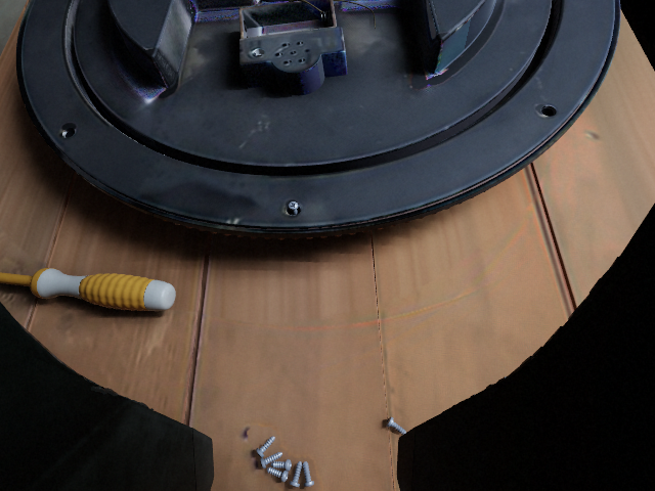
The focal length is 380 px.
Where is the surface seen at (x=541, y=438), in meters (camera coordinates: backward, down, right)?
(-0.042, 0.021, 0.023)

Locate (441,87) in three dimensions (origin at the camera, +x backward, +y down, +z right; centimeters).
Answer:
(-20.9, -8.6, 6.2)

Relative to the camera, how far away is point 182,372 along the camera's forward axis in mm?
186

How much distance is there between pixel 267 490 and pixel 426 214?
143 millimetres

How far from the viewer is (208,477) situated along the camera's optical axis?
0.09 m

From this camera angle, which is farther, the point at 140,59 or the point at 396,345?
the point at 140,59

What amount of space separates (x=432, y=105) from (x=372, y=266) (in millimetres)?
91

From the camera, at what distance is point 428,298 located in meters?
0.20

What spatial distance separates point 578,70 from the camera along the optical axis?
0.21 m

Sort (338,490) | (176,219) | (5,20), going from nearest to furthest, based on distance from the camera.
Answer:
(338,490), (176,219), (5,20)

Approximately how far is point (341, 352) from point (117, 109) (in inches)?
7.28

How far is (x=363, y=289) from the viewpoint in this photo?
0.656ft

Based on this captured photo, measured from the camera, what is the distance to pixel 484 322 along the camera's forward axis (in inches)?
7.50

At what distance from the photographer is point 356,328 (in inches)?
7.55

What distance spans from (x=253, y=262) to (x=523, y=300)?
0.464 feet

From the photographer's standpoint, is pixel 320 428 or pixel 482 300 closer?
pixel 320 428

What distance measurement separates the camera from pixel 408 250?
0.684 ft
